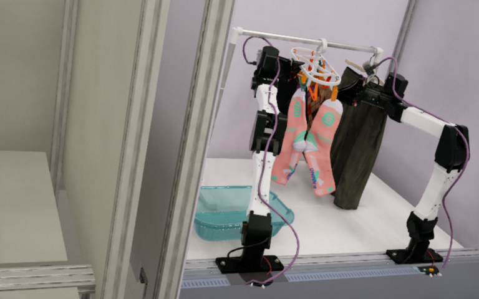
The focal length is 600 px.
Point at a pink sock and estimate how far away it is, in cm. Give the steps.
Location: (297, 117)
Edges: (281, 184), (304, 98)
Apparent size = √((304 − 281)² + (184 − 98)²) = 89 px
Real size ≈ 34.1 cm
Depth = focal length × real size / apparent size = 600 × 34.1 / 89 = 229.9 cm
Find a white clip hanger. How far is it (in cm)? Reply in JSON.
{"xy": [304, 80], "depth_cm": 211.3}
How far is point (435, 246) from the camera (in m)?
2.12
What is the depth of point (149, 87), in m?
1.08
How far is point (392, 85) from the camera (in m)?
2.02
